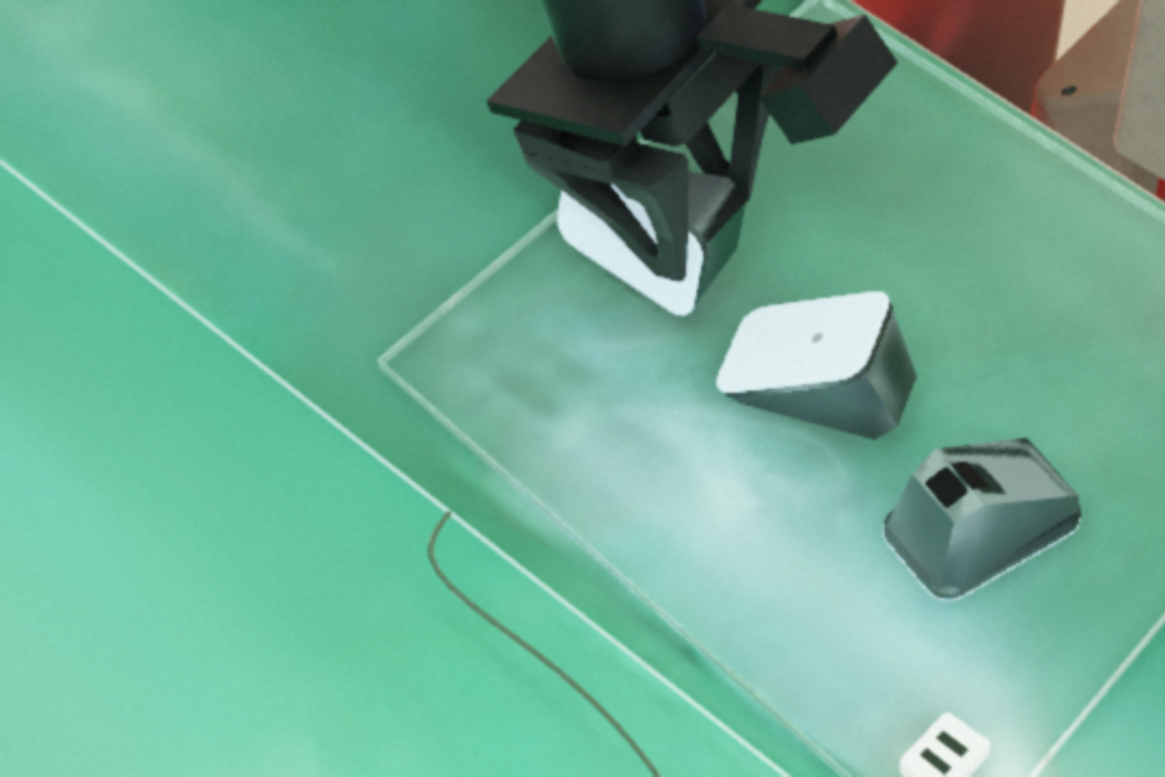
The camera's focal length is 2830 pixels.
Q1. How broad is the charging dock at (807, 367)?
A1. Probably around 5.0 cm.

Q2. Range to the charging dock at (807, 367)?
A2. It's 107.7 cm away.

Q3. How far does the charging dock at (807, 367) extend at its longest?
A3. Looks like 7.3 cm.

